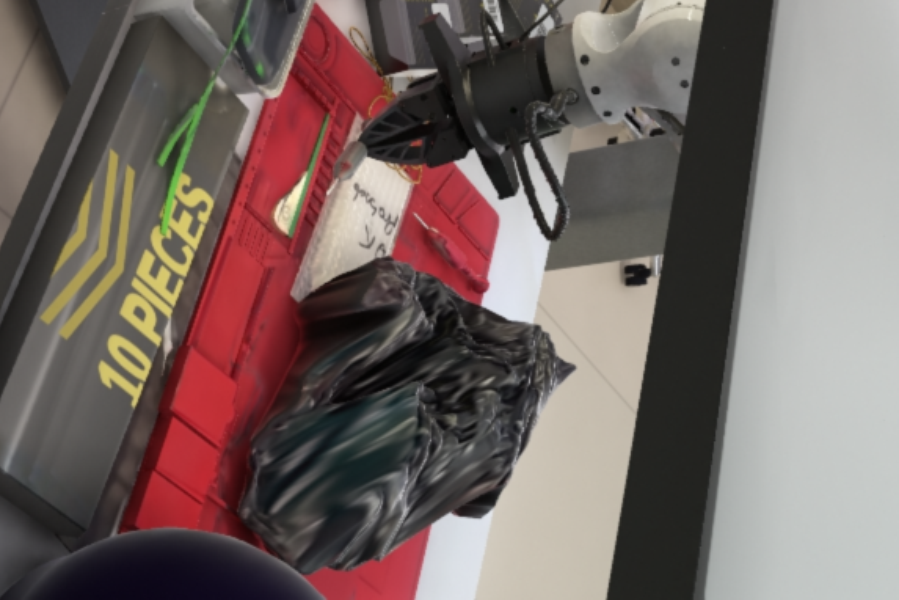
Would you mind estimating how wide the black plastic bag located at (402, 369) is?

7.3 in

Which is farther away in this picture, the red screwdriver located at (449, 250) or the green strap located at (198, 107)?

the red screwdriver

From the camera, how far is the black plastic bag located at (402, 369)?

44.8 in

